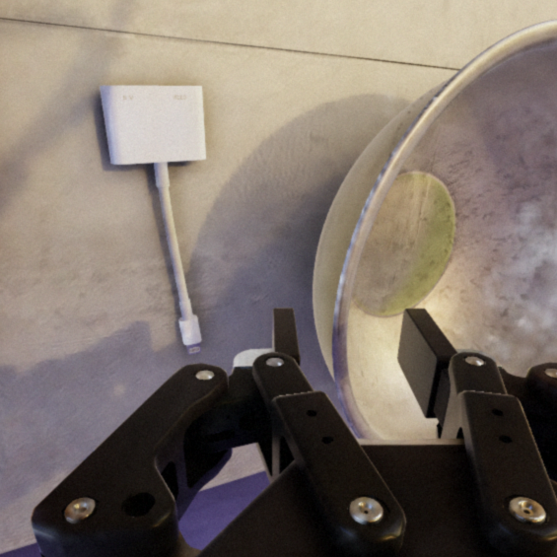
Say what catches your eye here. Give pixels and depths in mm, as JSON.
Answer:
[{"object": "white adaptor cable", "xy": [177, 137], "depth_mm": 196}]

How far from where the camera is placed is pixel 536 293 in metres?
0.30

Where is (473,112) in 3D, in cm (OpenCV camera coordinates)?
(9.4, -7.7, 25.2)

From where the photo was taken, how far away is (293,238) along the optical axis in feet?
0.81

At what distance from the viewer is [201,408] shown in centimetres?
10.7

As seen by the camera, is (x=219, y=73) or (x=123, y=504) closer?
(x=123, y=504)

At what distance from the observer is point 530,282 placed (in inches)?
11.73

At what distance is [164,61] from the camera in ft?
0.65

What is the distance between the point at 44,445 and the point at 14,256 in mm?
88

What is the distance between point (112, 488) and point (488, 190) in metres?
0.27

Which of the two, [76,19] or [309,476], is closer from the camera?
[309,476]

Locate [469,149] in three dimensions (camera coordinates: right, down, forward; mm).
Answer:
(101, -65, 272)

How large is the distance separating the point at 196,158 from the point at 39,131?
57 mm

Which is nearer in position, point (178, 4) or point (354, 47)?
point (178, 4)

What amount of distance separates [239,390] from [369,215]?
7.9 centimetres

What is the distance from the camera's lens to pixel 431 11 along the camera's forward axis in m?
0.25

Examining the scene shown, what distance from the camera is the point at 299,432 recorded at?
0.09 meters

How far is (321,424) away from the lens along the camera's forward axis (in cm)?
9.1
